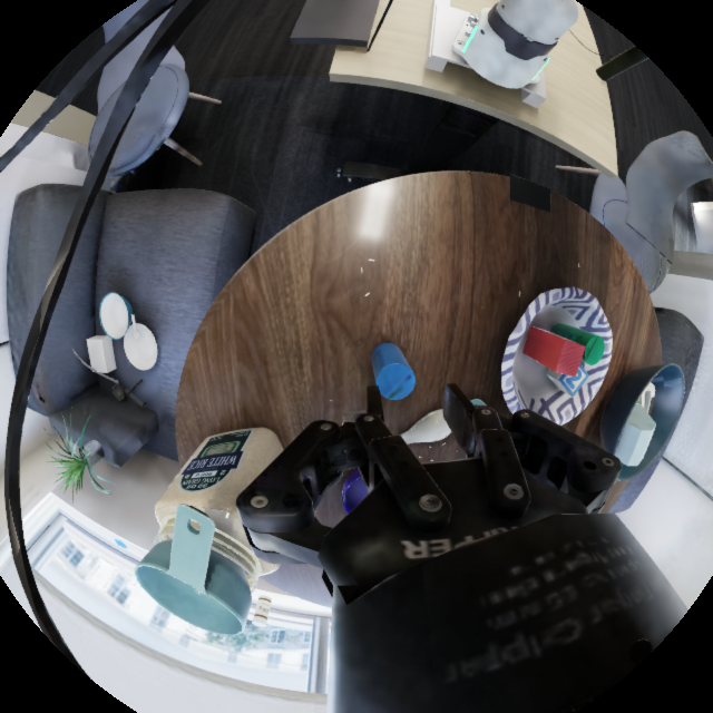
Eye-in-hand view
Which is farther away in this picture, the green cylinder @ (576, 334) or the green potted plant @ (94, 455)?
Answer: the green potted plant
Depth estimate for the spot at pixel (172, 498), please.
Answer: approx. 0.182 m
Is the spot at pixel (382, 426) or the spot at pixel (342, 261) the nearer one?
Answer: the spot at pixel (382, 426)
Less than 0.32 m from the camera: is that where the blue cylinder @ (384, 358) is? Yes or no?
Answer: yes
What's the 3D distance the blue cylinder @ (384, 358) to the green cylinder @ (576, 334)?
Answer: approx. 0.188 m
